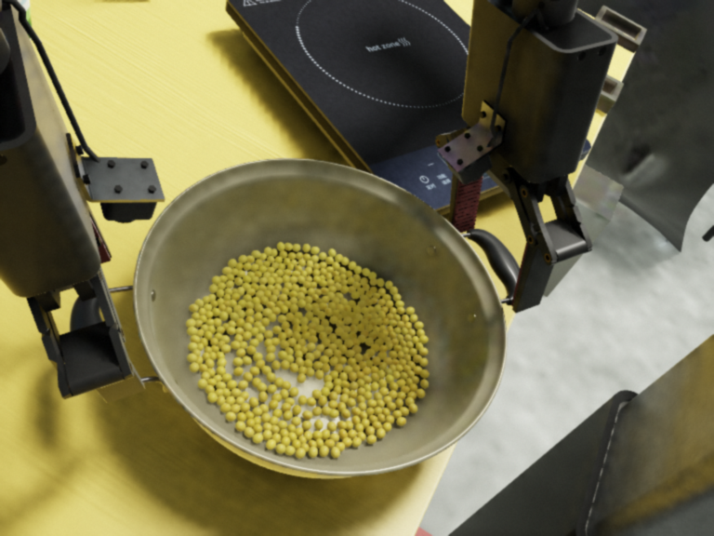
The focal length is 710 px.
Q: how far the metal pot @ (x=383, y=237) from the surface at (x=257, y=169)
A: Close to 4.9 inches.
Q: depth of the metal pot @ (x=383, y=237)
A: 24.1 inches, roughly.
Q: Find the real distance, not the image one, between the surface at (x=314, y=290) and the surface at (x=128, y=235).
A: My estimate is 6.3 inches.
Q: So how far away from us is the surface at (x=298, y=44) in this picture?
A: That's 28.5 inches.
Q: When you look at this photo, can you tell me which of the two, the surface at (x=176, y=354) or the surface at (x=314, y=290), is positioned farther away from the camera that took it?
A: The surface at (x=314, y=290) is more distant.
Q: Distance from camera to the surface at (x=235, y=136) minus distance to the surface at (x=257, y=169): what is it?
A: It's 5.0 inches deeper.
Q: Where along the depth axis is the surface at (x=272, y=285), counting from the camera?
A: That's 23.2 inches.
